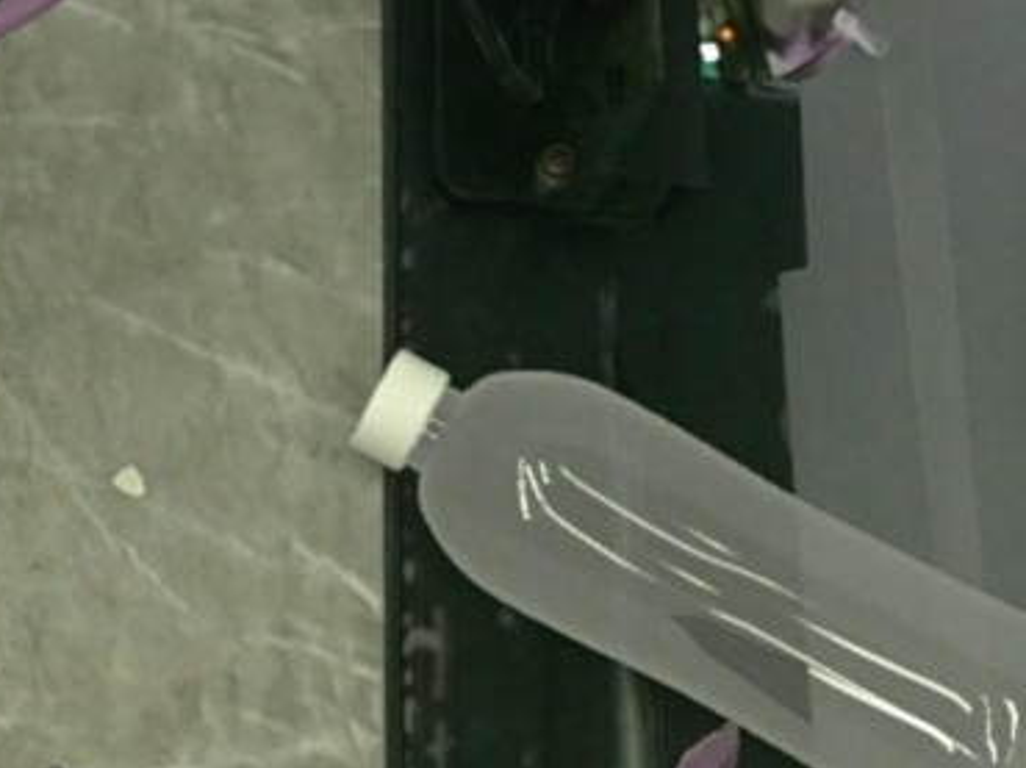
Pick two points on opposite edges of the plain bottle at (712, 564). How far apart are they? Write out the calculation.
Physical span: about 6.1 cm
Edges: (652, 676), (760, 476)
Span in the image = sqrt((760 - 652)^2 + (676 - 476)^2) = 227 px
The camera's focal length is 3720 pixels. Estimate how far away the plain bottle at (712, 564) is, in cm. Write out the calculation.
Distance = focal length * physical span / span in the image = 3720 * 6.1 / 227 = 100.0 cm
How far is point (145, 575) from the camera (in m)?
1.03
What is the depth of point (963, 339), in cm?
111.2
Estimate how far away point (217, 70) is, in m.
1.12
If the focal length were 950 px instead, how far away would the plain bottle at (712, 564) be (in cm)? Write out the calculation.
Distance = focal length * physical span / span in the image = 950 * 6.1 / 227 = 25.5 cm
